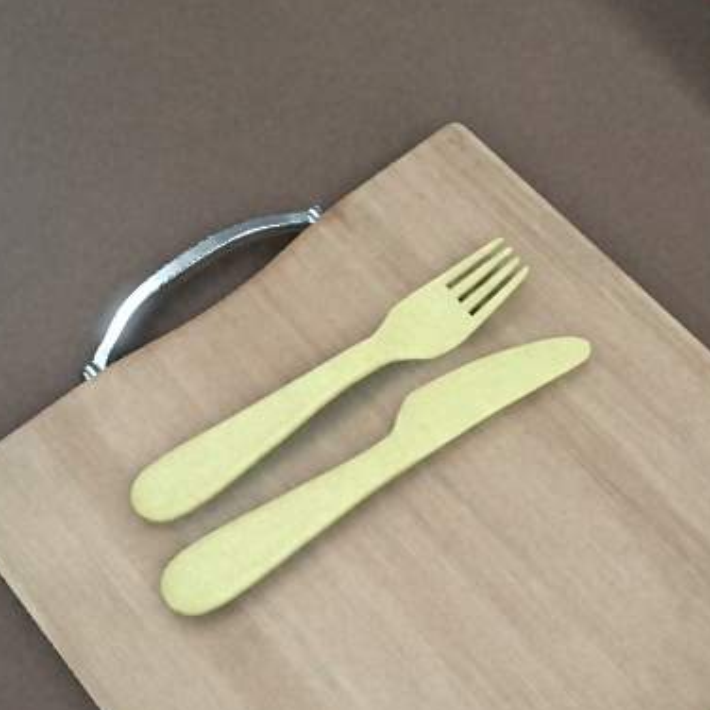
Q1. Need depth of the yellow knife seen at column 199, row 578 from the camera.
A1. 349 mm.

Q2. Which would the camera see as farther away: the spot at pixel column 580, row 82 or the yellow fork seen at column 206, row 469?
A2. The spot at pixel column 580, row 82.

Q3. Determine whether the spot at pixel column 193, row 610 is located at a distance greater than 200 mm from the camera. True or false?
A3. True.

Q4. What's the distance from my viewpoint to the spot at pixel column 144, row 452?
A4. 375 mm.

Q5. What's the camera's distance to the spot at pixel column 348, row 646?
A5. 347 mm.

Q6. Please tell me the depth of the spot at pixel column 548, row 391 as seen from the camera.
A6. 386 mm.

